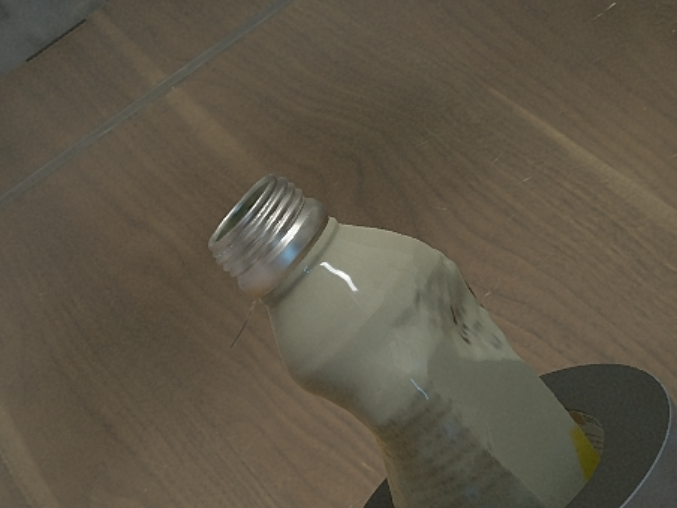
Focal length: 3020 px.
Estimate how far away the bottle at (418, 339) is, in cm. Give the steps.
Actual span ≈ 6.2 cm
Edge pixels: (334, 403), (476, 296)
Span in pixels = √((476 - 334)² + (403 - 296)²) = 178 px
Depth = focal length × actual span / span in pixels = 3020 × 6.2 / 178 = 105.2 cm
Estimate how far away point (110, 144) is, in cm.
171.0
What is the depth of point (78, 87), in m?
1.832
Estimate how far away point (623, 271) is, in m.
1.216
